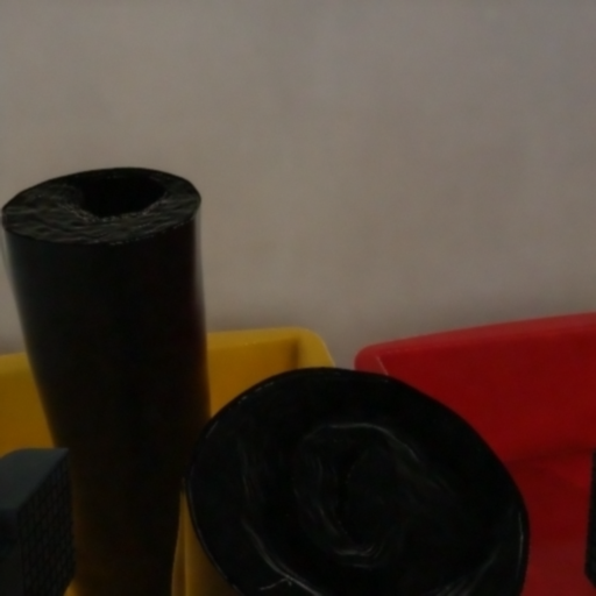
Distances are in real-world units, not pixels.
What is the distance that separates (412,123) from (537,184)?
0.218ft

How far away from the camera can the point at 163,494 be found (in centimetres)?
19.2

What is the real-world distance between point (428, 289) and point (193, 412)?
16.5cm

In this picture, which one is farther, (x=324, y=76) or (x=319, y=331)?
(x=319, y=331)

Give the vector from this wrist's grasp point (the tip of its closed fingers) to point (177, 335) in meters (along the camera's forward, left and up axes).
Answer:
(0.079, 0.034, 0.020)

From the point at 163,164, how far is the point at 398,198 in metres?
0.098

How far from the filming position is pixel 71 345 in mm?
162

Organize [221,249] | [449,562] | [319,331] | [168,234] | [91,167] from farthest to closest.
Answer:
[319,331]
[221,249]
[91,167]
[168,234]
[449,562]

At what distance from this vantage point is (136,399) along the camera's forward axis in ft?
0.568

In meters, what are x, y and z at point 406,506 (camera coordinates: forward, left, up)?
(0.086, -0.013, -0.025)

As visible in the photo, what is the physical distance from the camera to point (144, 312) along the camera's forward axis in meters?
0.162

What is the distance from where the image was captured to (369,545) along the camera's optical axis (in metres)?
0.081

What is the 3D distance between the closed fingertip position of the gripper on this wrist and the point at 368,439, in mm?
12

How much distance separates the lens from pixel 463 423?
10.0cm

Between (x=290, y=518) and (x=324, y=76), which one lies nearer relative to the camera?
(x=290, y=518)

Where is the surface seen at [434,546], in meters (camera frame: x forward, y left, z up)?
(0.083, -0.016, -0.029)

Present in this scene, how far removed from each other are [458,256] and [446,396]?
6.5 cm

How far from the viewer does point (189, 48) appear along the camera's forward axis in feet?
0.831

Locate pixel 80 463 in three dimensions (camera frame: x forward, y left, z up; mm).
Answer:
(184, 56, -43)

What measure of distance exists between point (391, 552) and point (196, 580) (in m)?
0.022

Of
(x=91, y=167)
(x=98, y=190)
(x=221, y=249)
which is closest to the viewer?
(x=98, y=190)

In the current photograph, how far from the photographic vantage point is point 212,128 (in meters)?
0.269

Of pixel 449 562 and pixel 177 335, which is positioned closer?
pixel 449 562

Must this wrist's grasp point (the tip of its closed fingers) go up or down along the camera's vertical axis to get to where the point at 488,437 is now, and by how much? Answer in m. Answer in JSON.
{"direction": "down", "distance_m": 0.032}

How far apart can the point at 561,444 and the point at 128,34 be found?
251 mm

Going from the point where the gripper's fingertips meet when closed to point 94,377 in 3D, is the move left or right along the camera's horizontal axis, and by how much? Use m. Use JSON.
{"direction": "left", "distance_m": 0.052}

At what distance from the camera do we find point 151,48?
0.251 meters
